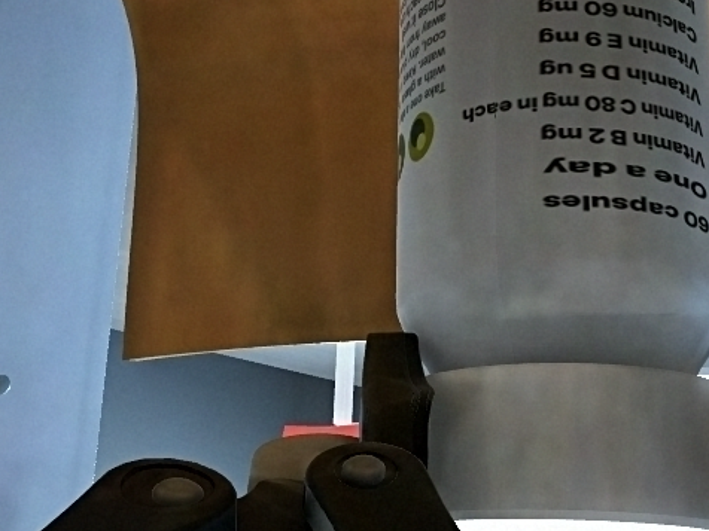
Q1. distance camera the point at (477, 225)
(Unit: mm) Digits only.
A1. 153

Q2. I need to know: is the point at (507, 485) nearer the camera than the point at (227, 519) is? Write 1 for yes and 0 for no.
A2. 0

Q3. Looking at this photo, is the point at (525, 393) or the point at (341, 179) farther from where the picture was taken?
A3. point at (341, 179)

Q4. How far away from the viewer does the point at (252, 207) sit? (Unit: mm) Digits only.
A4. 383

